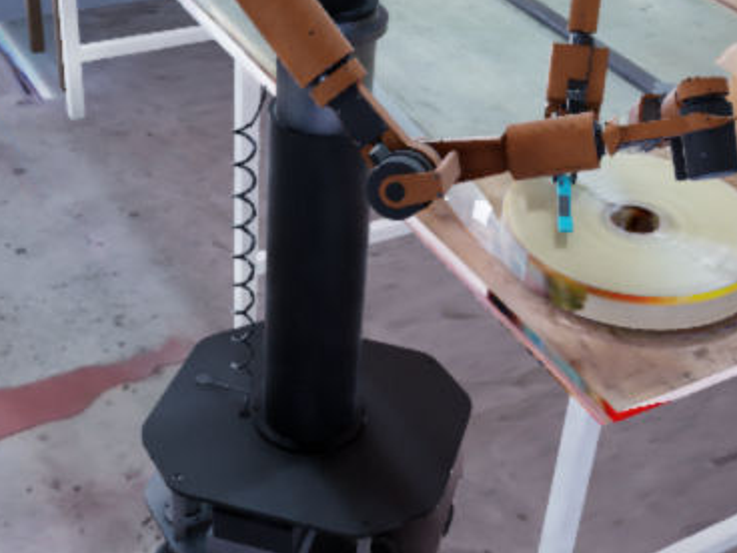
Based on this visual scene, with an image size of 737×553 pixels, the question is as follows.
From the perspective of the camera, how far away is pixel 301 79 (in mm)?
1240

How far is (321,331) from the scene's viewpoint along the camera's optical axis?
1.906m

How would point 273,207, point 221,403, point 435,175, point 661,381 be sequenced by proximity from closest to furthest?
point 435,175
point 661,381
point 273,207
point 221,403

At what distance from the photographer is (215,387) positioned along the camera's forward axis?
2154 millimetres

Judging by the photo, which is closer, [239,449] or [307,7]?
[307,7]

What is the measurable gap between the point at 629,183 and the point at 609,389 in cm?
44.4

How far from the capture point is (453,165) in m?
1.267

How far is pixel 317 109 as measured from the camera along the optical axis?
1.693 m

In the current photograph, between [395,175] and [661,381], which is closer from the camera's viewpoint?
[395,175]

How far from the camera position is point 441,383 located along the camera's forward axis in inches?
86.52

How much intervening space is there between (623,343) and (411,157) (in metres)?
0.576

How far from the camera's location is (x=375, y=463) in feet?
6.646

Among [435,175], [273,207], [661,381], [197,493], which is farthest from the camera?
[197,493]

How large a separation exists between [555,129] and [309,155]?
54.0 cm

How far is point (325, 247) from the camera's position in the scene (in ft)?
5.955

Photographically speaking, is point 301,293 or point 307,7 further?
point 301,293

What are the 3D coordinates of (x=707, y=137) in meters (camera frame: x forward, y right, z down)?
(1.220, 0.337, -0.138)

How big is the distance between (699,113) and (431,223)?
70.7 centimetres

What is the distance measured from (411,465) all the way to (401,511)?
4.10 inches

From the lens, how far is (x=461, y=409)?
7.036ft

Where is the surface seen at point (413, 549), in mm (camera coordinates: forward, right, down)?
(2066, 75, 453)

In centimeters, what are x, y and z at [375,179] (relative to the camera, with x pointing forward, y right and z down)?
(120.9, 0.7, -9.5)

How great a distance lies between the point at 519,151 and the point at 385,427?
0.923 m
